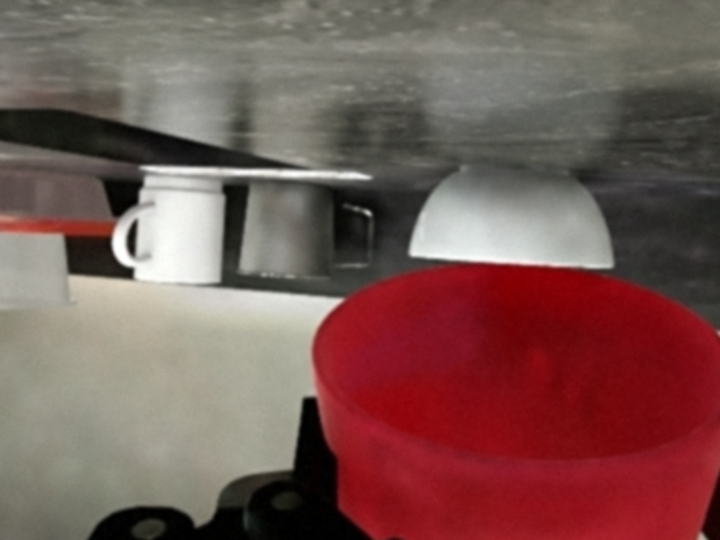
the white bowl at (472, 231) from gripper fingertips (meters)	0.234
